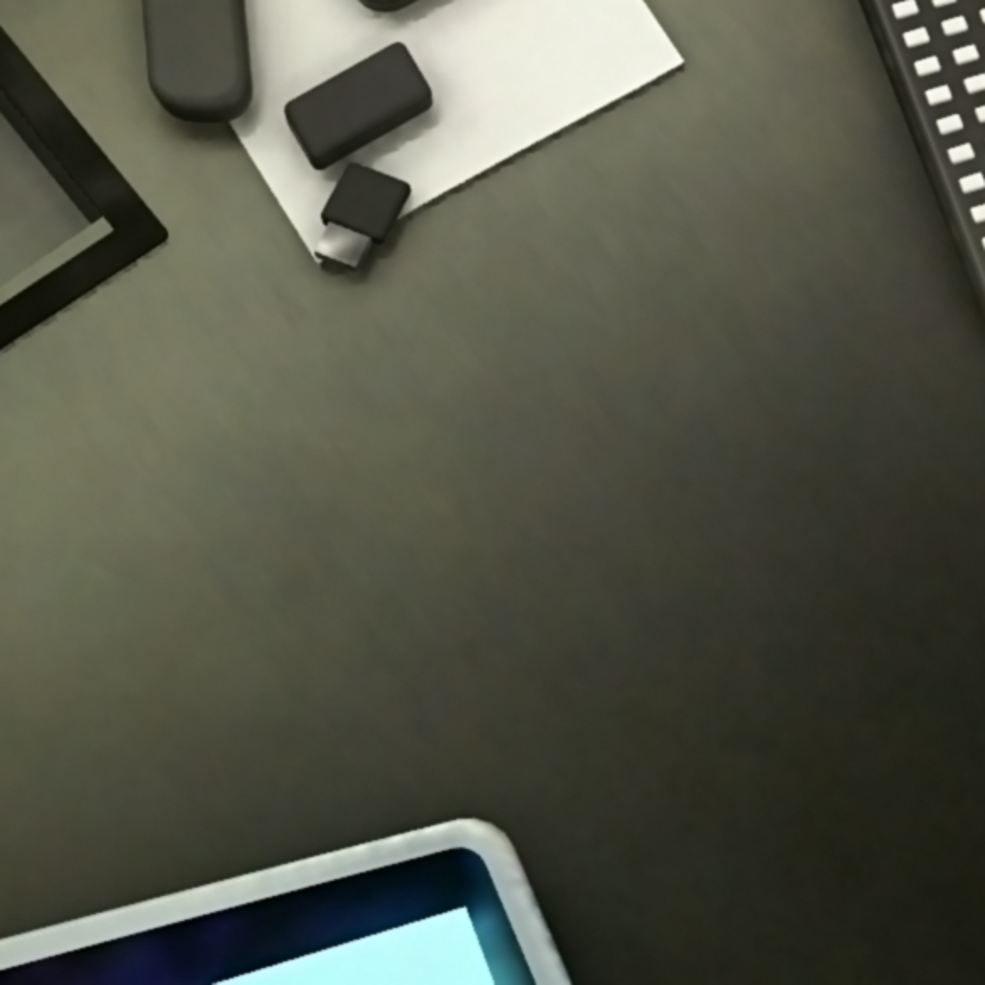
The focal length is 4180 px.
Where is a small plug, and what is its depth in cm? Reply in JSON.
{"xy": [367, 219], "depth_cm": 131.7}
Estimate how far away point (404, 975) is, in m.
1.195
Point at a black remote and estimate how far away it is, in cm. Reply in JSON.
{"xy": [972, 110], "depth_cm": 131.0}
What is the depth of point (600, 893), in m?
1.241
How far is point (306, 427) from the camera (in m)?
1.301
